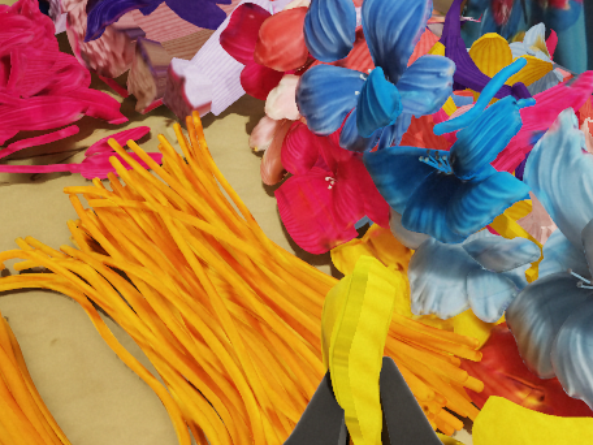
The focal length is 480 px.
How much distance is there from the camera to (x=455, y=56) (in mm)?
370

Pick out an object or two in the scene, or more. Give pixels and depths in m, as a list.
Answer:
- orange pipe cleaners [239, 269]: 0.321 m
- light blue artificial flower [592, 256]: 0.190 m

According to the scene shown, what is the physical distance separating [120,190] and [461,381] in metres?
0.286

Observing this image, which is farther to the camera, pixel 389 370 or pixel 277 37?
pixel 277 37

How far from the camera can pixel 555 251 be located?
9.67 inches

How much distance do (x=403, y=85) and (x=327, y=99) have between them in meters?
0.064

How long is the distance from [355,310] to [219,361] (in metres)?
0.227

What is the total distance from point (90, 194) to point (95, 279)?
0.080 m

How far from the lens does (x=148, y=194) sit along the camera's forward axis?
362 millimetres

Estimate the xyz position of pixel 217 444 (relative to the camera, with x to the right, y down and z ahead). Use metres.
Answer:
(-0.045, 0.130, 0.283)

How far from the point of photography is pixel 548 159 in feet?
0.714

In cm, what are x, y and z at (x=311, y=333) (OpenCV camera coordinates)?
(0.9, 6.6, 28.4)

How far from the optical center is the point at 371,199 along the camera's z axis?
34.3 cm

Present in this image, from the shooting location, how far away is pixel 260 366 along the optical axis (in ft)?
0.960

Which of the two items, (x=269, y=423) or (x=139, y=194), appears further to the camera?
(x=139, y=194)

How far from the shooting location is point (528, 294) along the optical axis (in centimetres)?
25.0

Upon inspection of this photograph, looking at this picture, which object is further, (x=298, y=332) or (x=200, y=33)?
(x=200, y=33)

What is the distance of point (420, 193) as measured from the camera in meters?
0.274
